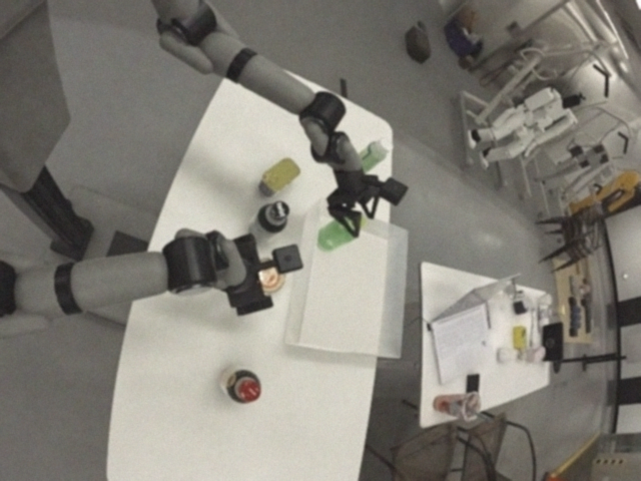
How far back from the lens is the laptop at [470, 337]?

106.7 cm

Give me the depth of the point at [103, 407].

94.2 cm

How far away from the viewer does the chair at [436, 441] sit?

117.6 cm

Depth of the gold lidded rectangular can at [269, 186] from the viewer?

67.6 cm

